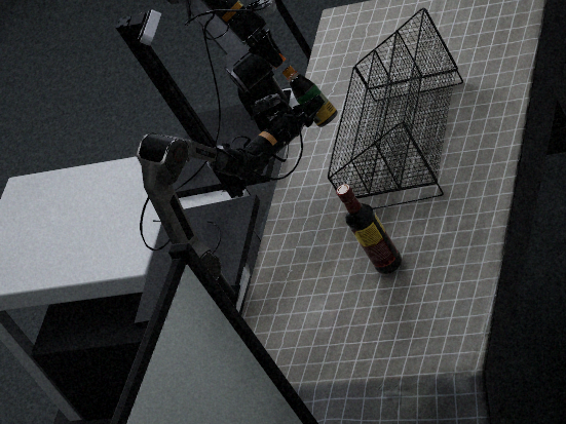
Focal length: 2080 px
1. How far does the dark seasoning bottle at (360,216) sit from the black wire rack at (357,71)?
Approximately 0.56 m.
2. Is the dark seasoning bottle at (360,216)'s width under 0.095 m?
Yes.
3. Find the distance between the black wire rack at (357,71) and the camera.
Approximately 4.78 m.
